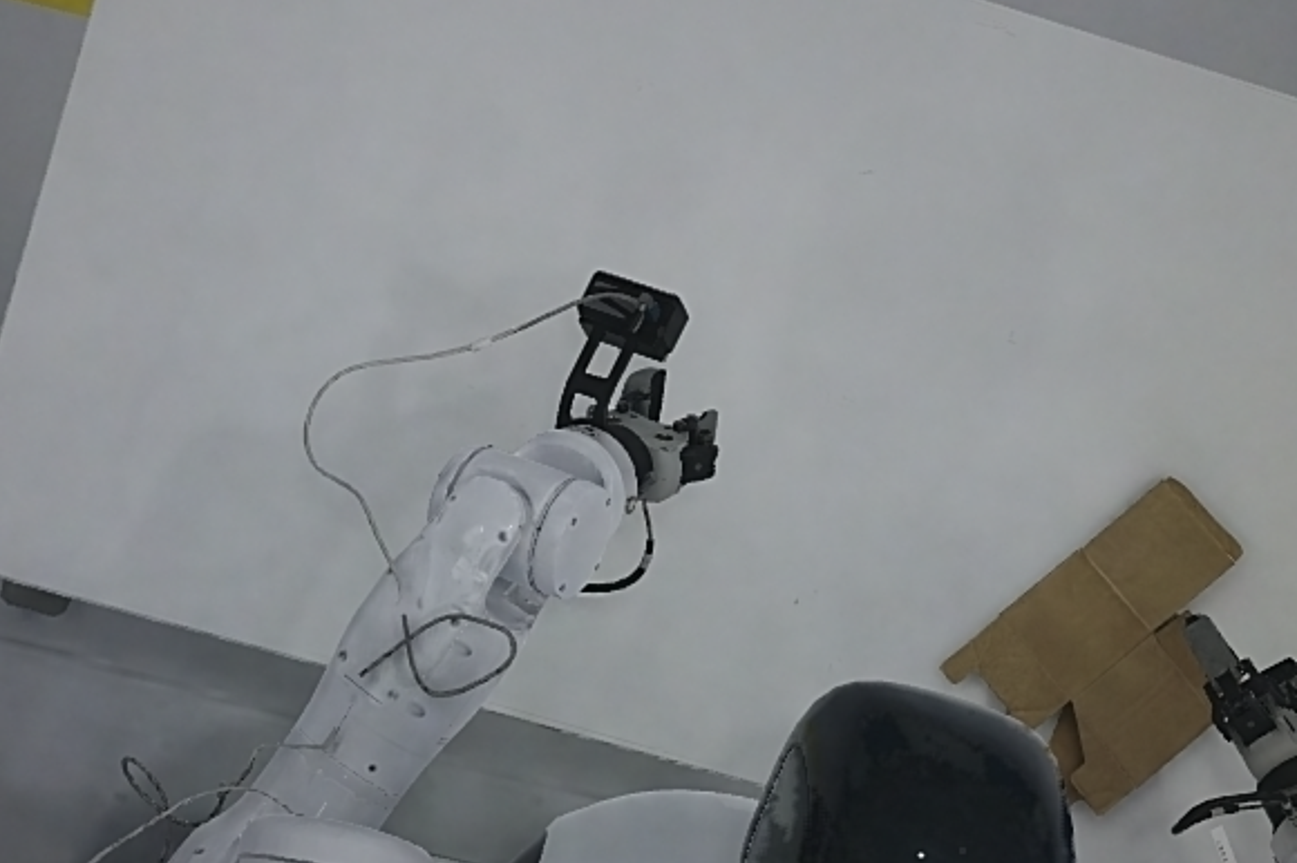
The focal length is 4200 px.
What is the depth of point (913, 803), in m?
2.096
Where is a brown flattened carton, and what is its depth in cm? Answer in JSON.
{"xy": [1139, 696], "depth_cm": 302.8}
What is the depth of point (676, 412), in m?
2.997
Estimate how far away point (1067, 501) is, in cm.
305.2
